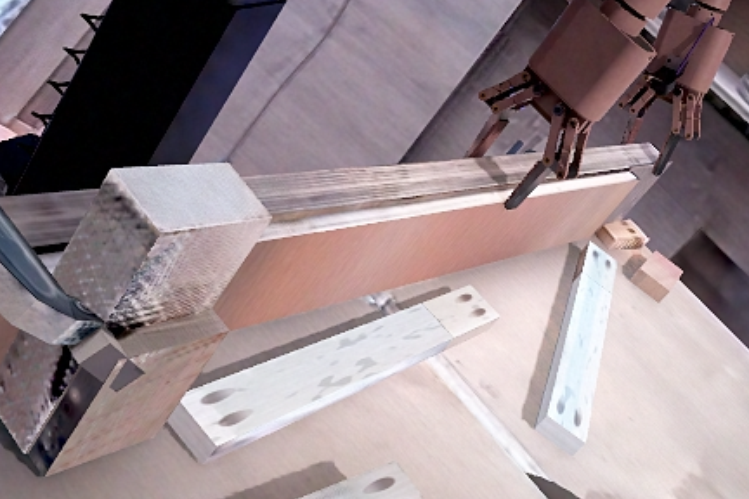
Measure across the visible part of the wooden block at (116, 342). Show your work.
Physical size: about 19.9 cm
Edges: (42, 474), (218, 162)
Apparent size = sqrt((218 - 42)^2 + (474 - 162)^2) = 358 px
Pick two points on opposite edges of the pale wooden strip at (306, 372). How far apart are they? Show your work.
Physical size: about 4.8 cm
Edges: (296, 350), (323, 408)
Apparent size = sqrt((323 - 296)^2 + (408 - 350)^2) = 64 px
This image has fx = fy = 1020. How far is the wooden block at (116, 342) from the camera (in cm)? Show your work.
Distance from the camera = focal length * physical size / apparent size = 1020 * 19.9 / 358 = 56.7 cm
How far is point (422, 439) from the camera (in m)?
0.801
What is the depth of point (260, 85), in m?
2.275
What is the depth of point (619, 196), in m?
1.257
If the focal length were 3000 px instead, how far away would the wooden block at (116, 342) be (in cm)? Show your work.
Distance from the camera = focal length * physical size / apparent size = 3000 * 19.9 / 358 = 166.8 cm
